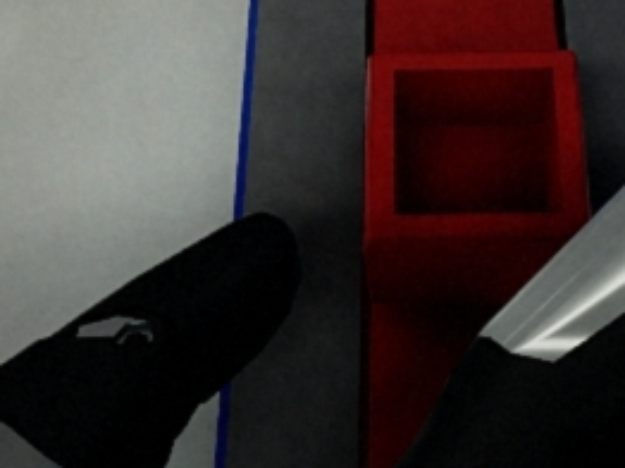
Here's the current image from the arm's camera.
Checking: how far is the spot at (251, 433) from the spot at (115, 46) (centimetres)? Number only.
10.9
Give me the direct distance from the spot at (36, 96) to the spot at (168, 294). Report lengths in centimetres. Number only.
12.4
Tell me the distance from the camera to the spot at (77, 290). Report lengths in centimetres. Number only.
21.5
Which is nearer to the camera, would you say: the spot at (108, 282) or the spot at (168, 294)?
spot at (168, 294)
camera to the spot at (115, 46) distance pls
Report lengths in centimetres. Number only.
23.7
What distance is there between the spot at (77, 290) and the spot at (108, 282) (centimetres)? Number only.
0.6
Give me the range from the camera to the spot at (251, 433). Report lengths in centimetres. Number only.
15.7
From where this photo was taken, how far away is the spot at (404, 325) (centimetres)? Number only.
16.1
